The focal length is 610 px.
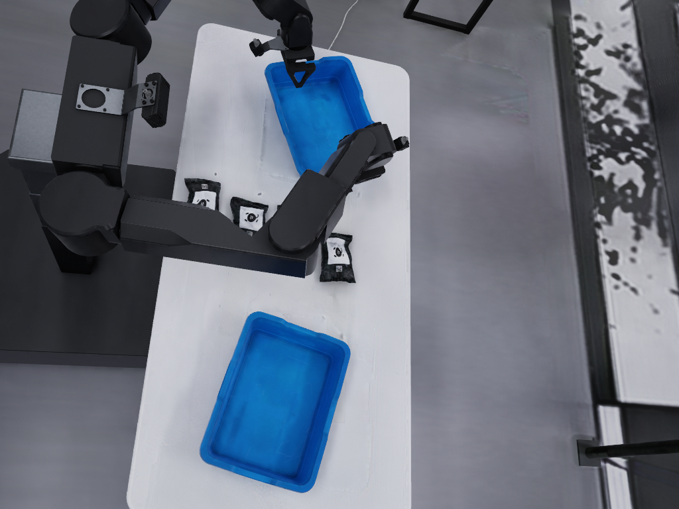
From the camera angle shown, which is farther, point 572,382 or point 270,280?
point 572,382

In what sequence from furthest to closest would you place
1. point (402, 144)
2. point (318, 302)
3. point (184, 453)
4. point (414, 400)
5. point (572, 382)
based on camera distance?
point (572, 382) > point (414, 400) > point (318, 302) > point (402, 144) > point (184, 453)

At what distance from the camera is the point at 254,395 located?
1.288m

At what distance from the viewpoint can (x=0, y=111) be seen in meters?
2.106

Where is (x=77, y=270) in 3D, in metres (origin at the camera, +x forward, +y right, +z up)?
(1.728, -0.746, -0.044)

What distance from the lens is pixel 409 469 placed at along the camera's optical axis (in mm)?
1329

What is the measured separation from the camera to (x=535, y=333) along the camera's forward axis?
240.6 centimetres

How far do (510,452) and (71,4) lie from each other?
236.2cm

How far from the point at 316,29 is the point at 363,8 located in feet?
0.905

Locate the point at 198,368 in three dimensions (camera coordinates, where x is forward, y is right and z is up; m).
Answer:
(1.277, -0.297, -0.241)

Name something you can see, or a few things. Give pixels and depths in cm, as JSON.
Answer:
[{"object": "black packet", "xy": [339, 265], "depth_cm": 141.7}, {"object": "blue bin", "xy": [296, 384], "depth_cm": 132.1}]

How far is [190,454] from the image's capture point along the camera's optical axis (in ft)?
3.990

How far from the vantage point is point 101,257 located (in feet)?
5.880

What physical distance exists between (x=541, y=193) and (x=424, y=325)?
34.16 inches

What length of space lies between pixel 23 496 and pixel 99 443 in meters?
0.236

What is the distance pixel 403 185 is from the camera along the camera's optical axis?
5.176 ft

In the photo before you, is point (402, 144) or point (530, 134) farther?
point (530, 134)

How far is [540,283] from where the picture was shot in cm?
249.5
